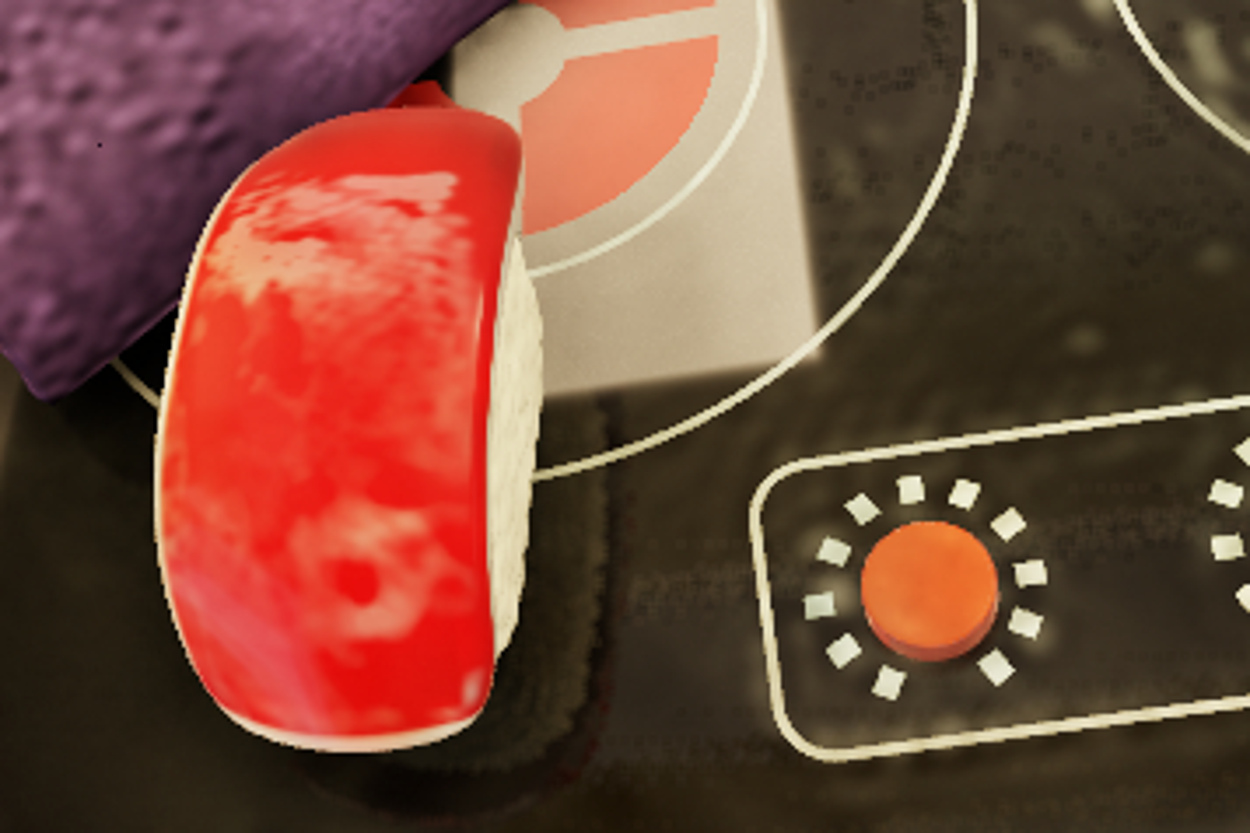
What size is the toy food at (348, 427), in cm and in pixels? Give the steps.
True size ≈ 5.8 cm
Endpoints: (316, 748), (380, 109)
Apparent size = √((380 − 316)² + (748 − 109)²) = 642 px
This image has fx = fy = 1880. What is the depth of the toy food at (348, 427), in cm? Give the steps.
Distance from the camera = focal length × true size ÷ apparent size = 1880 × 5.8 ÷ 642 = 17.0 cm
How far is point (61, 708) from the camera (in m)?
0.180
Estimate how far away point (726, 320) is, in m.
0.192
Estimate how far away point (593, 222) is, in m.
0.201
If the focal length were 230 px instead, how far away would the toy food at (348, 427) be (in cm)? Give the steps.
Distance from the camera = focal length × true size ÷ apparent size = 230 × 5.8 ÷ 642 = 2.1 cm
